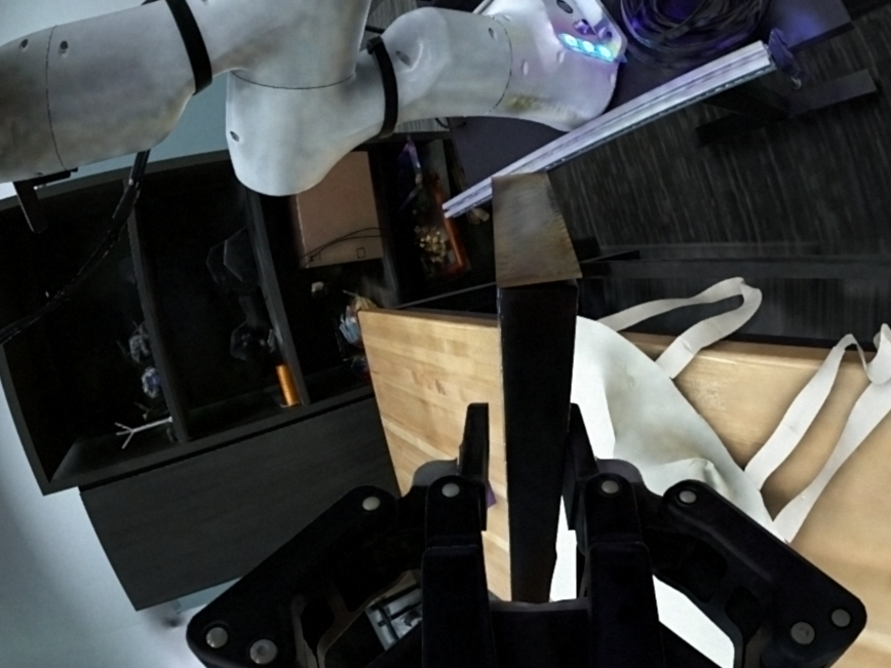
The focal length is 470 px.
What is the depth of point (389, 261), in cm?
145.5
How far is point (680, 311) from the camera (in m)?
1.530
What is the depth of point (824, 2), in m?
0.282
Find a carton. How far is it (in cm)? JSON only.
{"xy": [327, 207], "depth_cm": 128.6}
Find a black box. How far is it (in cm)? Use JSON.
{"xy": [547, 307], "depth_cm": 11.0}
